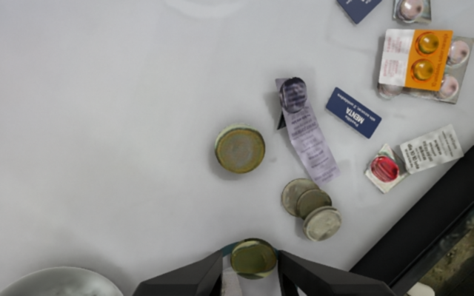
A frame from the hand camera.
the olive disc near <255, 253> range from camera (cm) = 14.0
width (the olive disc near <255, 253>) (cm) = 2.7
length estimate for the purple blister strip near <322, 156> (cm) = 6.5
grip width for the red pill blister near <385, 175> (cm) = 2.0
